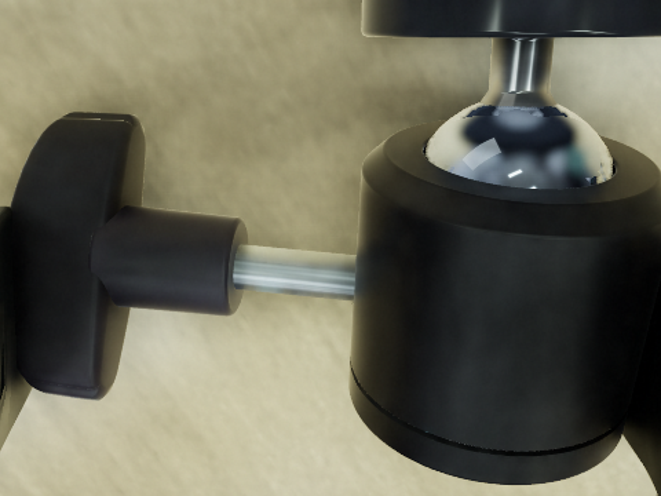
**Question:** The surface at 416,325 — depth?
**Answer:** 2.7 inches

**Question:** Figure out the depth difference between the surface at 260,138 and the closer surface at 559,272
**Answer:** 1.5 inches

**Question:** distance between the surface at 559,272 and the surface at 260,138?
**Answer:** 1.9 inches

**Question:** From this vantage point, how far off is the surface at 193,419?
**Answer:** 4.6 inches

